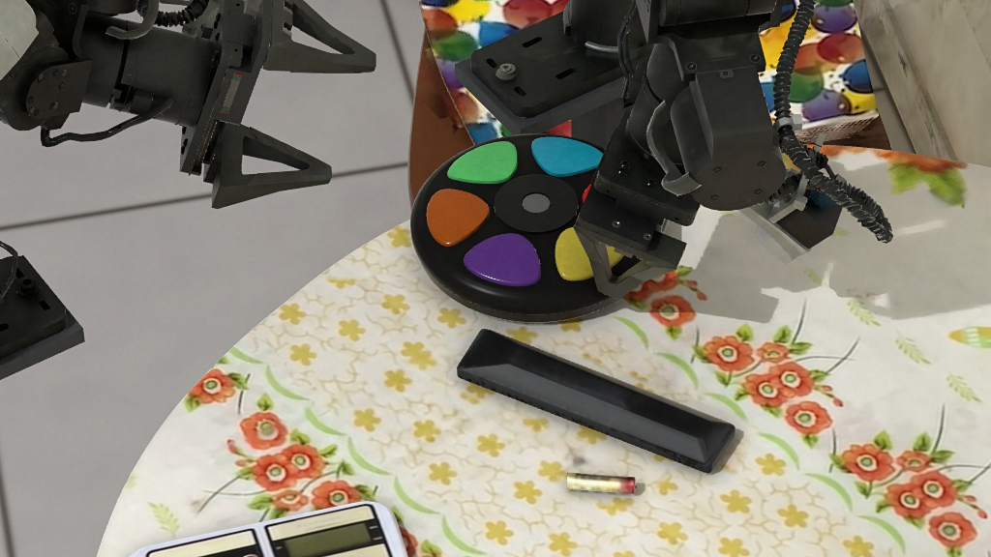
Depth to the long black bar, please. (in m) 2.08 m
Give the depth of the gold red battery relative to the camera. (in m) 2.07 m
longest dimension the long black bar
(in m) 0.18 m
